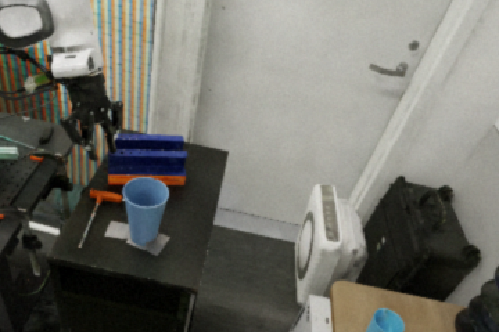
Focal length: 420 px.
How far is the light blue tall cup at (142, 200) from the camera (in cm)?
89.8
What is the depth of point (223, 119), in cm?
203.6
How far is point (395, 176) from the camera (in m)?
1.95
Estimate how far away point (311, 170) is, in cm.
215.7
